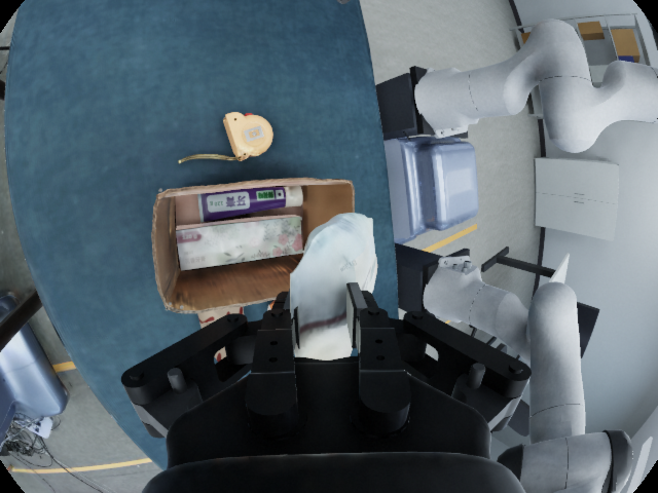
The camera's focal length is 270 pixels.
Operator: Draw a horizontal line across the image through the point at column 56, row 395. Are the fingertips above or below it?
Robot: Above.
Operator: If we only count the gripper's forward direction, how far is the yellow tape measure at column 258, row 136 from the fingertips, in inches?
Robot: 10.2 in.
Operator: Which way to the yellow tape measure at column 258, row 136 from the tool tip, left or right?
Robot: Left.
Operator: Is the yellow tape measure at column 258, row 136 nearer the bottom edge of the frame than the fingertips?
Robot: No.
